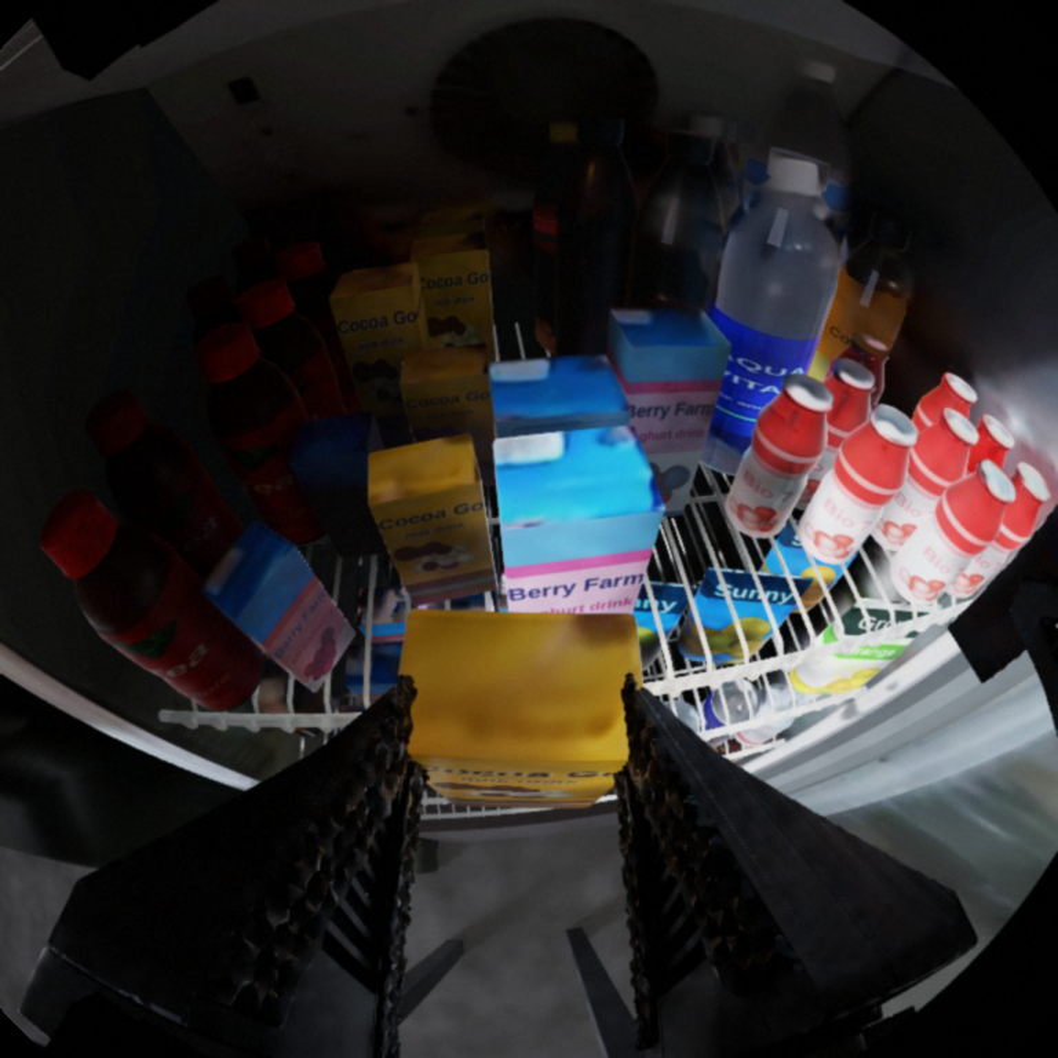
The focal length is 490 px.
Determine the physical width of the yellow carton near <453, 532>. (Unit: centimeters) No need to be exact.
Approximately 5 cm.
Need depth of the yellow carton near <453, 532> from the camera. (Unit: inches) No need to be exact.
Estimated at 8 in.
